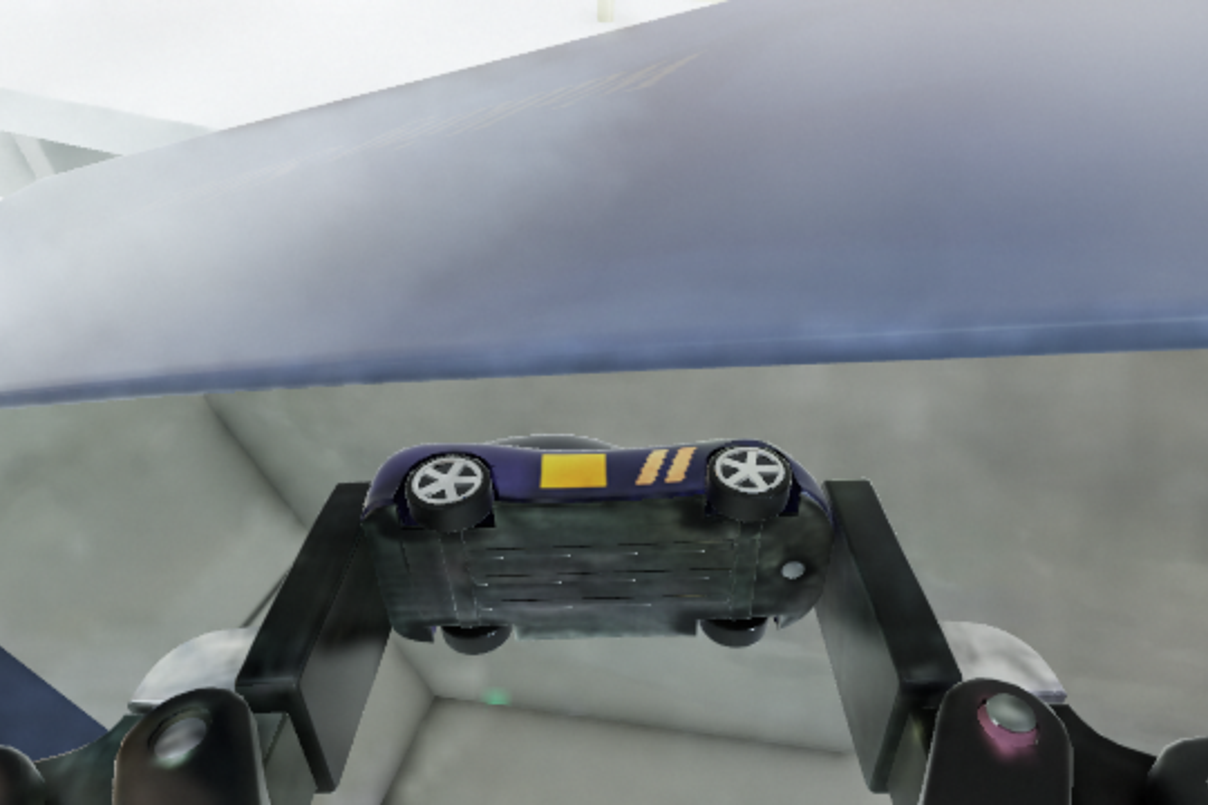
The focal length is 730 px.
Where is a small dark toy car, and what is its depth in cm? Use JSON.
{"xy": [450, 562], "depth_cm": 10.3}
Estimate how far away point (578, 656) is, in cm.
29.0
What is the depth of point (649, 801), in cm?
28.6
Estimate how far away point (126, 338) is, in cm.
6.5
